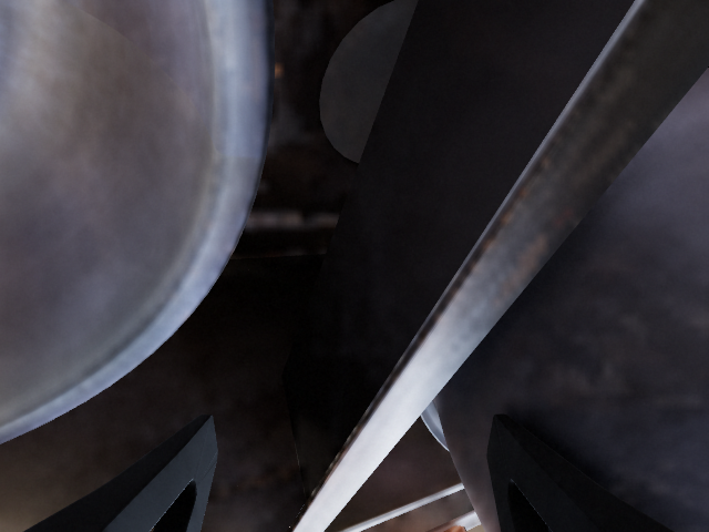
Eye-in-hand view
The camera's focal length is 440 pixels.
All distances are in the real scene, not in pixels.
distance the point at (95, 456) to the point at (592, 53)	10.6 inches
the point at (244, 439) camera range	10.2 inches
camera-to-point at (390, 282) distance	5.5 inches
nearest pick (the point at (95, 456), the point at (482, 249))	the point at (482, 249)
the point at (473, 374) ↔ the point at (390, 282) distance	1.5 inches
the point at (280, 45) distance from lens	9.4 inches
farther one between the point at (592, 53) and the point at (473, 374)	the point at (473, 374)
